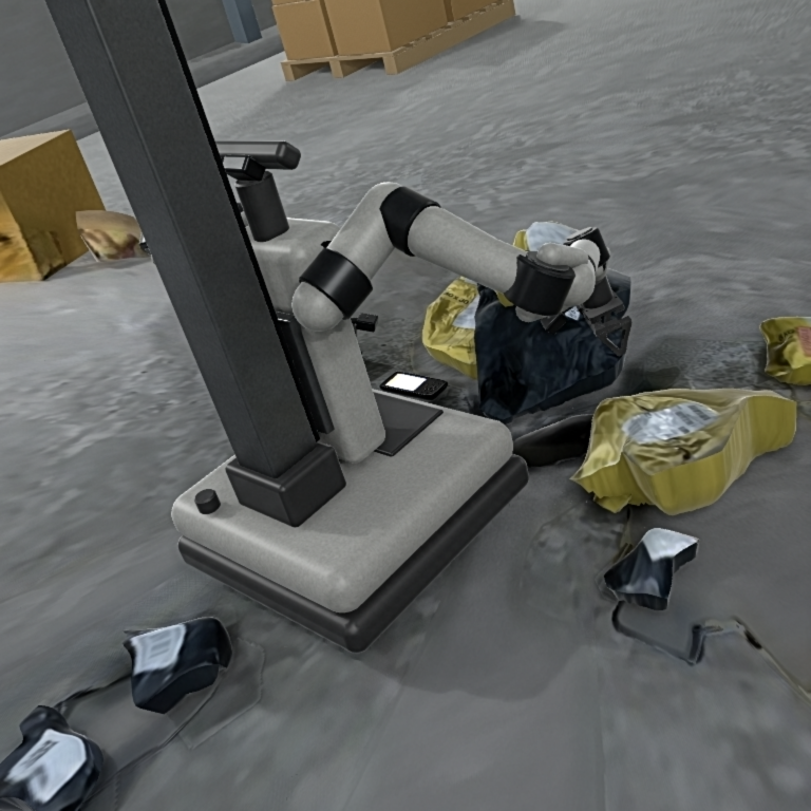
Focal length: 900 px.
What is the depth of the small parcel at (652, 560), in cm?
146.4
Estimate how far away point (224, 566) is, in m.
1.585
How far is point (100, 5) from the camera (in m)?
1.091
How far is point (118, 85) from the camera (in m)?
1.131
